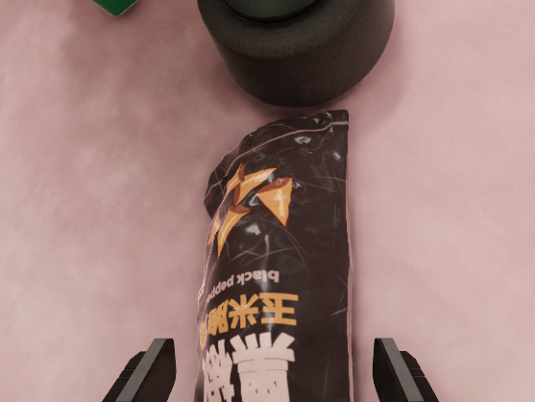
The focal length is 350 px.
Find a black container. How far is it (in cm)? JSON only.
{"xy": [287, 57], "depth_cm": 15.0}
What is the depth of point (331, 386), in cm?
15.7
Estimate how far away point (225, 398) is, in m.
0.159
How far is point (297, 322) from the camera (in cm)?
15.3
